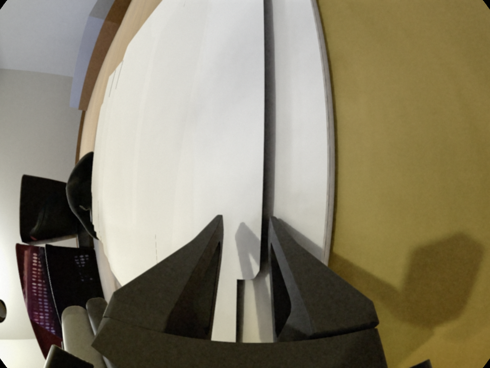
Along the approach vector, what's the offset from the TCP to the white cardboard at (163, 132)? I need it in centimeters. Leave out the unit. 12
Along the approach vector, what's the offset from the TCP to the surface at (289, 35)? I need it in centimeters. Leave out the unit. 6
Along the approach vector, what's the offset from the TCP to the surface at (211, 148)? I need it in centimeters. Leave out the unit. 5
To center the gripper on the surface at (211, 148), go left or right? left
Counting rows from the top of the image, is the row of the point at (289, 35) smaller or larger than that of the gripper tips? smaller
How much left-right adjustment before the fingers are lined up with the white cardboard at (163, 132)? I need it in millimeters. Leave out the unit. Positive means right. -96
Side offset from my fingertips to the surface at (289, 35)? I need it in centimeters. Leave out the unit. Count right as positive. 3
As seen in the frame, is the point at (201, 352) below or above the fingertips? below
